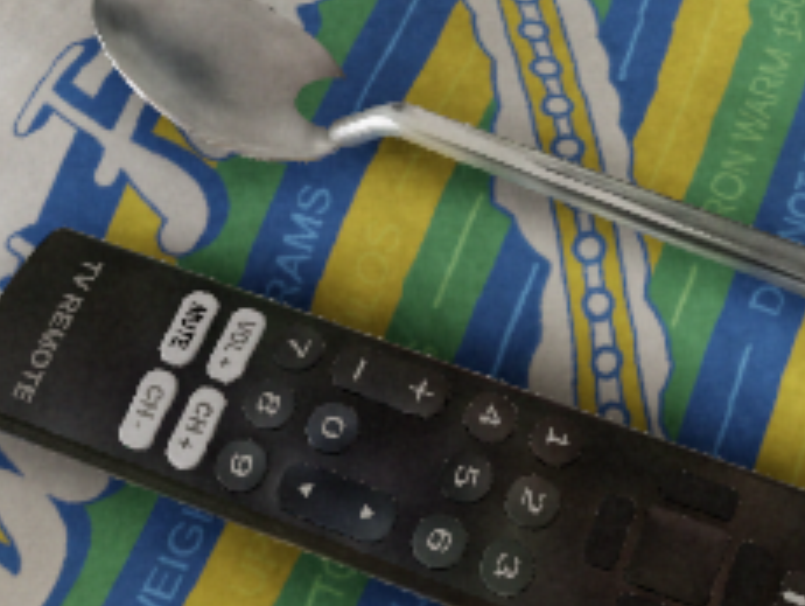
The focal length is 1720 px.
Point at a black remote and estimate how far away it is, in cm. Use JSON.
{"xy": [600, 534], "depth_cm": 26.3}
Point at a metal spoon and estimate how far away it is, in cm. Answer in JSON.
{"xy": [180, 36], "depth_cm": 30.9}
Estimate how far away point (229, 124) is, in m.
0.30
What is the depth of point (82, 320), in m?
0.29
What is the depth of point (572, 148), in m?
0.30
